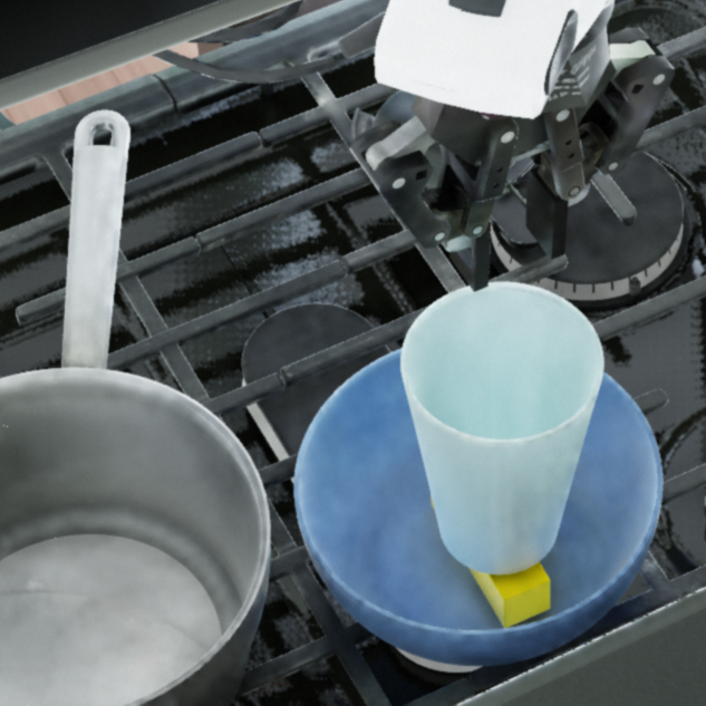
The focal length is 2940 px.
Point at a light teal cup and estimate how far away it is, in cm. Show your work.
Pixel: (465, 378)
Edges: (419, 447), (594, 404)
Size in the image = sqrt((594 - 419)^2 + (447 - 404)^2) = 180 px
Actual size ≈ 8.3 cm
Distance = focal length * actual size / size in the image = 2940 * 8.3 / 180 = 135.6 cm
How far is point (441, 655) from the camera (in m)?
1.323
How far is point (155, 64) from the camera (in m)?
2.937
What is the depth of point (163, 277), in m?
1.599
